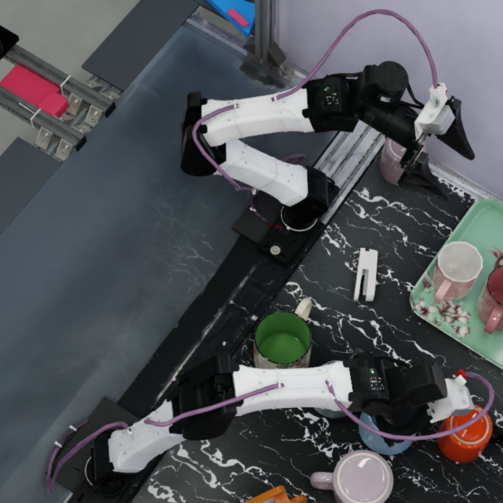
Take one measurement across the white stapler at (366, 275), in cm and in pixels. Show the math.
Actual span ≈ 10.0 cm
Endpoints: (363, 298), (370, 248)
Apparent span = sqrt((370 - 363)^2 + (298 - 248)^2) = 50 px
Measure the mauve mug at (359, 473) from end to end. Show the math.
Actual span ≈ 11.0 cm
Endpoints: (337, 502), (375, 453)
Apparent span = sqrt((375 - 337)^2 + (502 - 453)^2) = 62 px
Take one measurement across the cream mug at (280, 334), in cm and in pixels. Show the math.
Actual span ≈ 10.0 cm
Endpoints: (254, 334), (311, 334)
Apparent span = 311 - 254 = 57 px
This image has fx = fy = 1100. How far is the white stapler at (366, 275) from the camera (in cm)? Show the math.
Distance from the camera = focal length * actual span / apparent span = 1100 * 10.0 / 50 = 220.0 cm
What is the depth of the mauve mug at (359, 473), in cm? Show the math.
Distance from the camera = focal length * actual span / apparent span = 1100 * 11.0 / 62 = 195.2 cm
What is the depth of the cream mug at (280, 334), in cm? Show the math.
Distance from the camera = focal length * actual span / apparent span = 1100 * 10.0 / 57 = 193.0 cm
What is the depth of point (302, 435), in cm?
197.1
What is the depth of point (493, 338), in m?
2.069
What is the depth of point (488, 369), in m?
2.047
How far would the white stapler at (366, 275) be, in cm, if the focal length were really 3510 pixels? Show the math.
Distance from the camera = focal length * actual span / apparent span = 3510 * 10.0 / 50 = 702.0 cm
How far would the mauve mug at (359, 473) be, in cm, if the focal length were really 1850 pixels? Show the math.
Distance from the camera = focal length * actual span / apparent span = 1850 * 11.0 / 62 = 328.2 cm
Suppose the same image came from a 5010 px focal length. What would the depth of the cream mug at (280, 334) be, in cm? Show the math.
Distance from the camera = focal length * actual span / apparent span = 5010 * 10.0 / 57 = 878.9 cm
